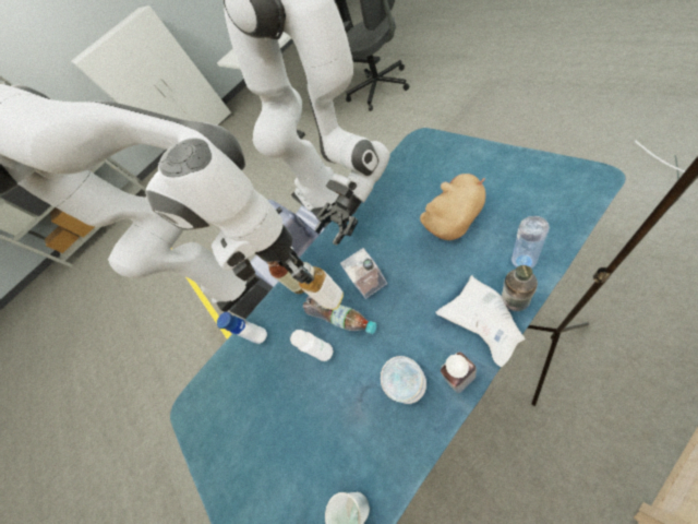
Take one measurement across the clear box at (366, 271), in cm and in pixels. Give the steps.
Actual size ≈ 7.9 cm
Opposite edges: (352, 281), (376, 265)
Apparent size = sqrt((376 - 352)^2 + (281 - 265)^2) = 29 px
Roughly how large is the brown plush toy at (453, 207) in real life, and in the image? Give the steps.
Actual size ≈ 20.0 cm
Opposite edges: (435, 235), (475, 176)
Apparent size = sqrt((475 - 435)^2 + (235 - 176)^2) = 71 px
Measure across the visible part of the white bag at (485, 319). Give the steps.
Actual size ≈ 10.6 cm
Opposite edges: (475, 332), (502, 299)
Apparent size = sqrt((502 - 475)^2 + (332 - 299)^2) = 43 px
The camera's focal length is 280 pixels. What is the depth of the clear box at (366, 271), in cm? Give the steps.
Depth = focal length * actual size / apparent size = 280 * 7.9 / 29 = 76.3 cm
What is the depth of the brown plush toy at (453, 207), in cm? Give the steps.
Depth = focal length * actual size / apparent size = 280 * 20.0 / 71 = 78.9 cm
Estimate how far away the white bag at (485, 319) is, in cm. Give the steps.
Depth = focal length * actual size / apparent size = 280 * 10.6 / 43 = 69.0 cm
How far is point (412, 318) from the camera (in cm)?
78.0
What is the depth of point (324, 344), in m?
0.773
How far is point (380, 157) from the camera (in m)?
0.858
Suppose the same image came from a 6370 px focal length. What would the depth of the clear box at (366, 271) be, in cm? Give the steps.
Depth = focal length * actual size / apparent size = 6370 * 7.9 / 29 = 1735.3 cm
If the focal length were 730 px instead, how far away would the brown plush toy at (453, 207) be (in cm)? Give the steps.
Depth = focal length * actual size / apparent size = 730 * 20.0 / 71 = 205.6 cm
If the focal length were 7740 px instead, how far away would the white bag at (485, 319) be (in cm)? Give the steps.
Depth = focal length * actual size / apparent size = 7740 * 10.6 / 43 = 1908.0 cm
